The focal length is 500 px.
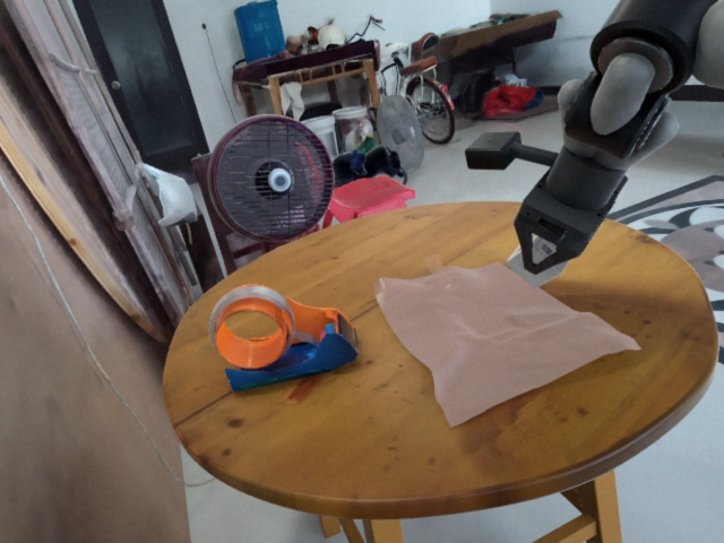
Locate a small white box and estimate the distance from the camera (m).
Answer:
(544, 277), 0.538 m

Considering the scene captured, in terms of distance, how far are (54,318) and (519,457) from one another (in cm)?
80.2

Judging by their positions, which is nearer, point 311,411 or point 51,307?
point 311,411

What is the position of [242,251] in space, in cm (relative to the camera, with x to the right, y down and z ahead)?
(-33.1, -5.4, 136.2)

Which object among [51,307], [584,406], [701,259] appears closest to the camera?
[584,406]

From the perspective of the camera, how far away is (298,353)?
570 millimetres

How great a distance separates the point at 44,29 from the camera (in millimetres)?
1297

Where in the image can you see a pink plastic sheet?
[499,337]

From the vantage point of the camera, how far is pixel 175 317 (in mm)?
1322

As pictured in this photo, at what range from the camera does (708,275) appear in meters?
1.584

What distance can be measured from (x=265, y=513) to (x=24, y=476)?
2.026ft

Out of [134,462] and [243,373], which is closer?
[243,373]

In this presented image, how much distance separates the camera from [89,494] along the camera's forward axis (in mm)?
681

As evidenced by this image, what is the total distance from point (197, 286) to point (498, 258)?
1808 mm

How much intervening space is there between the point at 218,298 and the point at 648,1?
63.1cm

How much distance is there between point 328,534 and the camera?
38.57 inches

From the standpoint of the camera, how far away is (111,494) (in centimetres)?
75.0

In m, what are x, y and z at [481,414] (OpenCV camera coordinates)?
(0.104, 0.125, 0.443)

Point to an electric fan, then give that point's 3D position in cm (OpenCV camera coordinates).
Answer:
(278, 206), at (-20.9, -16.2, 123.6)

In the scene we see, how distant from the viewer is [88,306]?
1.071 metres
